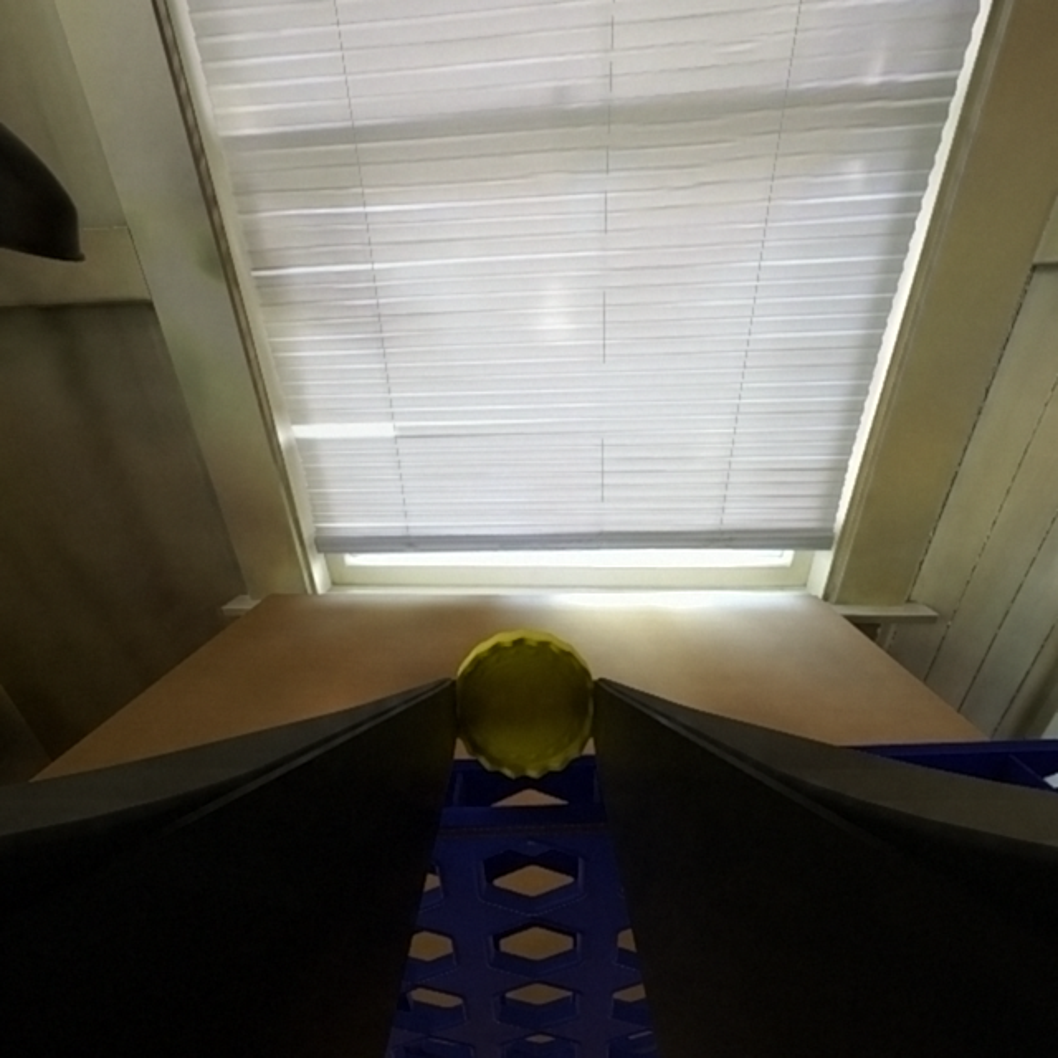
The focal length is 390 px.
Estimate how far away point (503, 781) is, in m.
0.100
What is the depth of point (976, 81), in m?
0.426
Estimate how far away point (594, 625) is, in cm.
56.2
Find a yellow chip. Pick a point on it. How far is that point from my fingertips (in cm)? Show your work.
Where the fingertips would meet: at (519, 697), depth ≈ 8.7 cm
Yellow chip: at (511, 685), depth ≈ 8.5 cm
Ahead = object depth − fingertip depth = 8.5 − 8.7 = -0.2 cm
Right of the fingertips ≈ -0.2 cm
Down from the fingertips ≈ -0.3 cm
Distance = √(ahead² + right² + down²) = √((-0.2)² + (-0.2)² + (-0.3)²) = 0.4 cm
